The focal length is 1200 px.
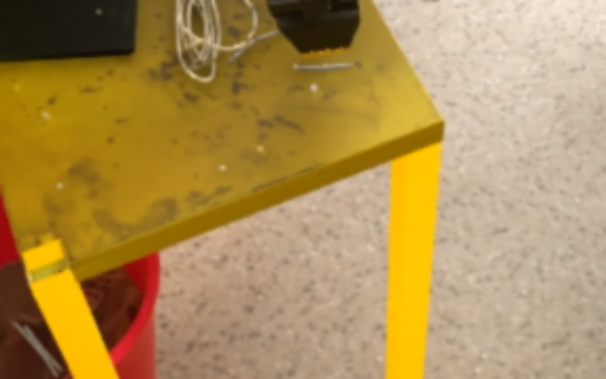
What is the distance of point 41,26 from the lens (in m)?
0.989

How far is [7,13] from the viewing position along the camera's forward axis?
998 millimetres

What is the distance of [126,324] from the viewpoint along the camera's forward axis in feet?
4.071

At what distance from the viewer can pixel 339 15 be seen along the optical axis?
857 mm
